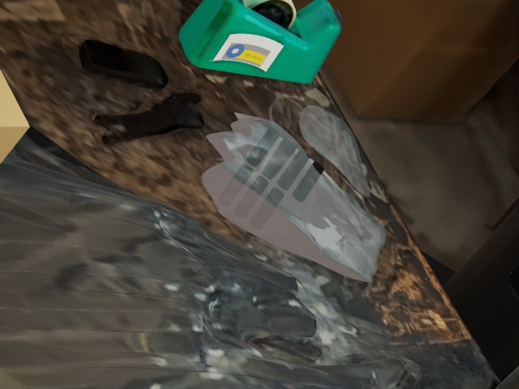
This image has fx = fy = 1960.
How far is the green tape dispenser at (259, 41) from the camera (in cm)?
260.9
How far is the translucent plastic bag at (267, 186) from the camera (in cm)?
241.5
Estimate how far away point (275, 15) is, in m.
2.537
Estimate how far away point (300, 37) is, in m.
2.564
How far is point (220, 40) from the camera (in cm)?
249.7
